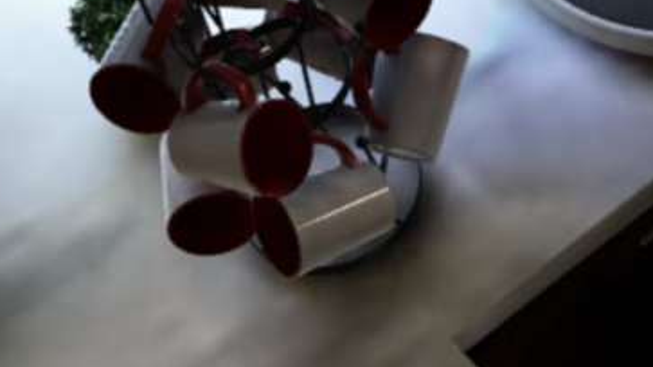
So how far away from us is pixel (608, 286) in this picture?
A: 1.0 m
B: 1.5 m
C: 0.6 m
D: 2.5 m
D
Tell me how far into the scene pixel (220, 342) sits, measured from the camera.
A: 0.7 m
B: 0.3 m
C: 1.3 m
D: 2.4 m
D
From the viewpoint of this shot, is the mug rack @ (256, 33) under 1 m away?
A: Yes
B: No
B
Does the hanging mug @ (315, 236) sit beyond the 1 m mark from the camera?
A: No
B: Yes
B
Is distance camera to pixel (369, 74) smaller than 3 m?
A: No
B: Yes
B
Straight-line distance, the mug rack @ (256, 33) to the hanging mug @ (315, 236)?
A: 0.8 m
B: 0.1 m
C: 0.4 m
D: 0.2 m
D
Taking 1 m as the threshold, is pixel (47, 184) beyond it from the camera?
A: Yes
B: No
A
